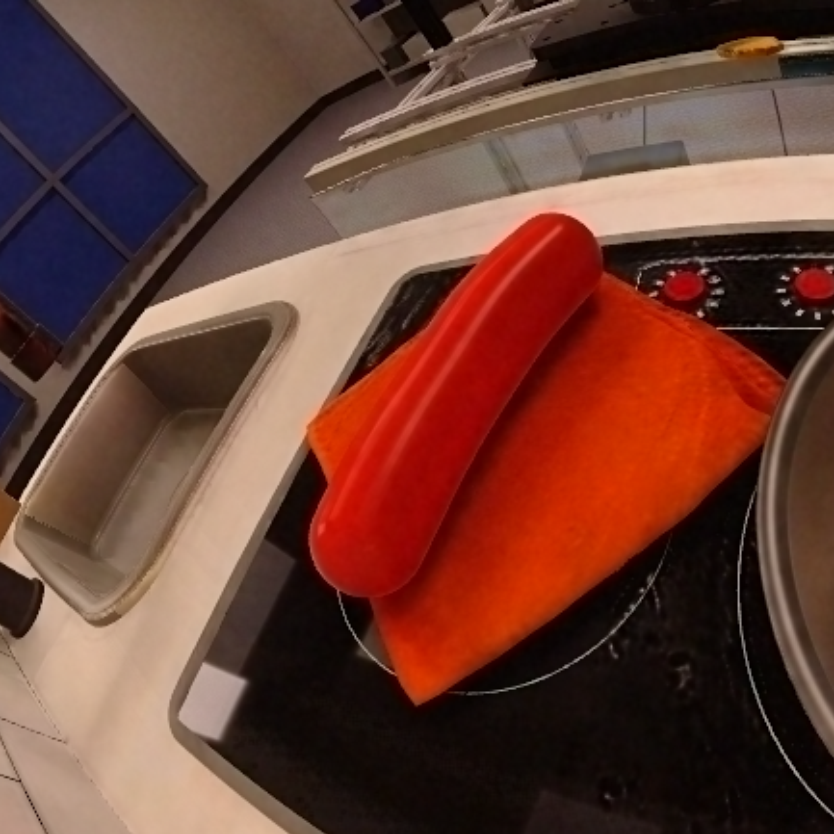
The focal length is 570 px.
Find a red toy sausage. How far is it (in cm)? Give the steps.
Location: (447, 395)
Opposite edges: (399, 368), (490, 425)
Size in the image = √((490 − 399)² + (425 − 368)²) = 107 px
Physical size ≈ 2.5 cm
Distance from the camera = focal length × physical size ÷ size in the image = 570 × 2.5 ÷ 107 = 13.3 cm
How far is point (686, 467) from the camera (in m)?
0.106
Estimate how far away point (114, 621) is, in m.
0.205
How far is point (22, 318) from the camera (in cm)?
20.1
